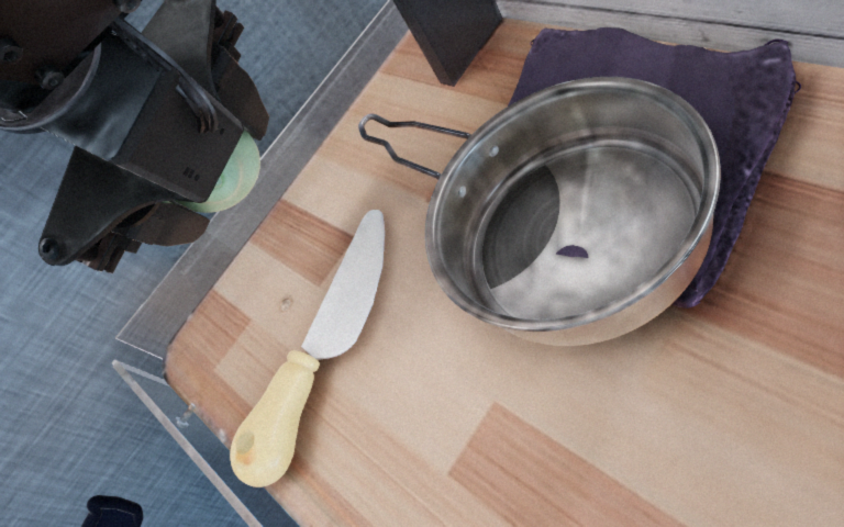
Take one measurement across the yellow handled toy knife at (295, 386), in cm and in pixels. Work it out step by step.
Real size ≈ 12.4 cm
Endpoints: (244, 482), (383, 224)
Apparent size = √((383 − 244)² + (482 − 224)²) = 293 px
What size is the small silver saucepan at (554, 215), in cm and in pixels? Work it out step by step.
Real size ≈ 9.6 cm
Endpoints: (425, 237), (718, 189)
Apparent size = √((718 − 425)² + (237 − 189)²) = 297 px
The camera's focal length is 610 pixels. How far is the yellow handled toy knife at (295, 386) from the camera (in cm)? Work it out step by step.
Distance = focal length × real size / apparent size = 610 × 12.4 / 293 = 25.8 cm
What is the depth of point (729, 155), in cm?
21.1
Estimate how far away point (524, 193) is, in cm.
24.2
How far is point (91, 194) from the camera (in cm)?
18.8
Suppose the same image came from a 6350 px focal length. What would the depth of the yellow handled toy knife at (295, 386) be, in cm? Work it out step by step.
Distance = focal length × real size / apparent size = 6350 × 12.4 / 293 = 268.7 cm
